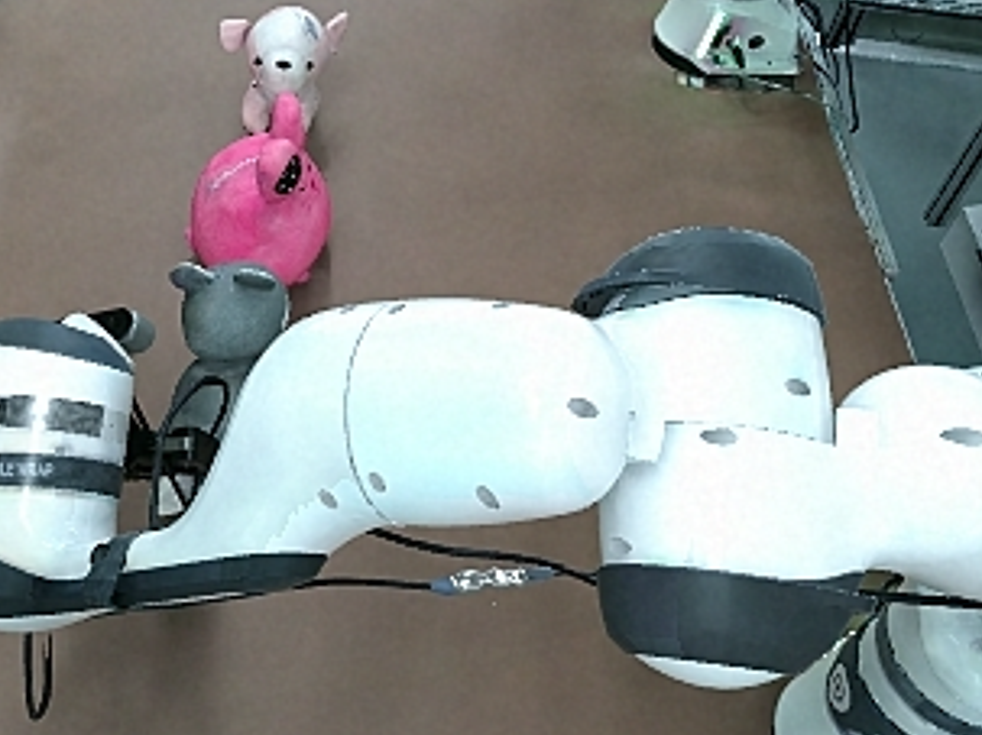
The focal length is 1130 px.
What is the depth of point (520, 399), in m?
0.479
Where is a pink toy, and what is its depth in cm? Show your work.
Pixel: (247, 218)
Endpoints: (204, 168), (330, 200)
Size in the image = √((330 - 204)² + (200 - 168)²) = 130 px
Real size ≈ 14.3 cm
Depth = focal length · real size / size in the image = 1130 · 14.3 / 130 = 124.3 cm
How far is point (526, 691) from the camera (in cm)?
98.0
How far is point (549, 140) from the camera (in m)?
1.528
